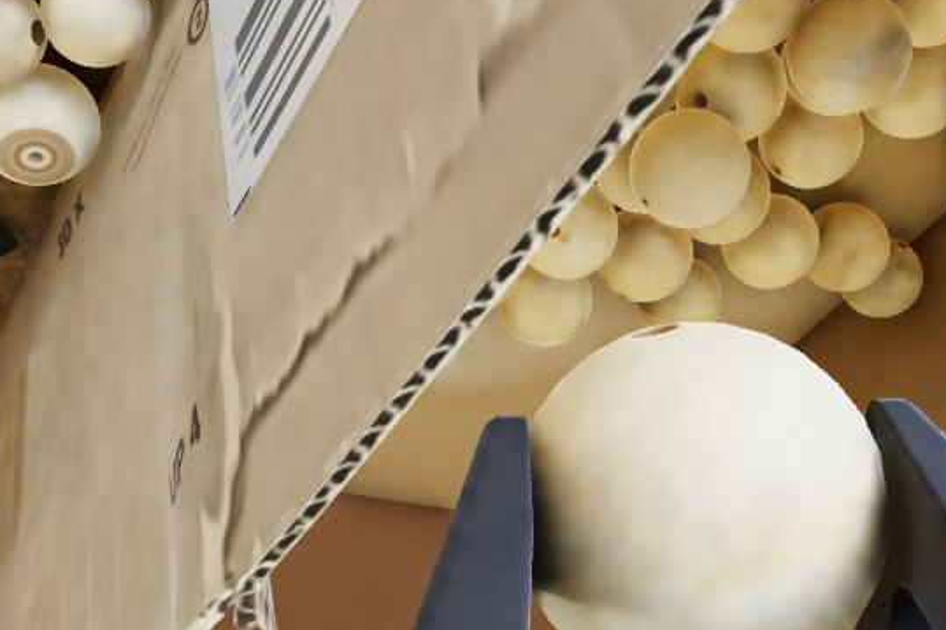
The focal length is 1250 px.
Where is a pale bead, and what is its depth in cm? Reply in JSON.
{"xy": [701, 153], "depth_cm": 30.0}
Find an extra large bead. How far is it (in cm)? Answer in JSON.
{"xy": [716, 467], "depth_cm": 9.0}
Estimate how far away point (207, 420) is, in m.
0.198
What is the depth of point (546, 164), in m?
0.133
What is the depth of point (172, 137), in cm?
25.2
